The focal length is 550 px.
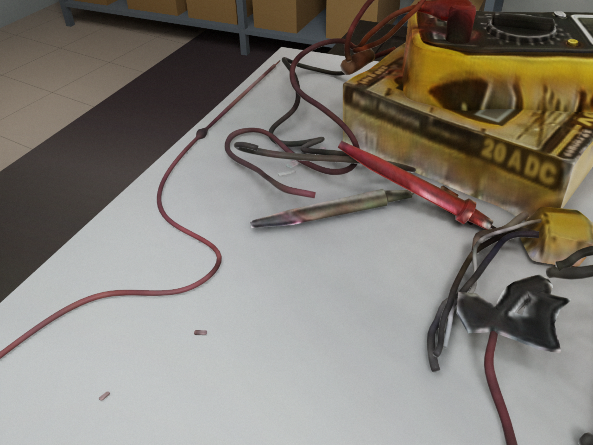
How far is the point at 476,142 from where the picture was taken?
332 millimetres

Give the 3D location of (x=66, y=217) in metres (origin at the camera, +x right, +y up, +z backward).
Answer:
(-0.673, 0.016, -1.612)

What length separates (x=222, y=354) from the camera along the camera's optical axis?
0.264 m

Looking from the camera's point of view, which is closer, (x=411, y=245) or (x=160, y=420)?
(x=160, y=420)

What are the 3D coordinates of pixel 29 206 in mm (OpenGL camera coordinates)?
(-798, 46, -1652)

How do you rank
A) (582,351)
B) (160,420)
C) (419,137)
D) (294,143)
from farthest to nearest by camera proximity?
(294,143) > (419,137) > (582,351) > (160,420)

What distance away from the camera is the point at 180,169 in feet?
1.262

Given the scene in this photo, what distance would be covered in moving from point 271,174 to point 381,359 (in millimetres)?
162

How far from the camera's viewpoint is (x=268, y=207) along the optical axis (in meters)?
0.350

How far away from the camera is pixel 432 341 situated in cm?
26.2

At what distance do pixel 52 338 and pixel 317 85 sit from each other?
0.304m

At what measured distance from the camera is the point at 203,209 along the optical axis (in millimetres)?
350

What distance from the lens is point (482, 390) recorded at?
0.809ft

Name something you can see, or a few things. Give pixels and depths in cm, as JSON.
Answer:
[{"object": "small yellow component", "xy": [568, 232], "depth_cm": 29.7}, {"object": "dark grey cable", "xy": [325, 156], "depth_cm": 33.5}, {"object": "dark red cable", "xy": [250, 167], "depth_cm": 36.3}, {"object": "grey-brown tapered rod", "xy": [339, 206], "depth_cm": 33.6}, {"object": "red wire", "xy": [54, 316], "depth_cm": 28.1}, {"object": "jagged black tape", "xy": [537, 321], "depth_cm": 24.6}]

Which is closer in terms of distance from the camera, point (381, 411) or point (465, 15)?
point (381, 411)

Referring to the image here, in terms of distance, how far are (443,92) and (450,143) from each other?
3.2 cm

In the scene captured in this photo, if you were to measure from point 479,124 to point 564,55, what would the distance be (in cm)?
6.1

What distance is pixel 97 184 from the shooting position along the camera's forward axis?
173.4 centimetres
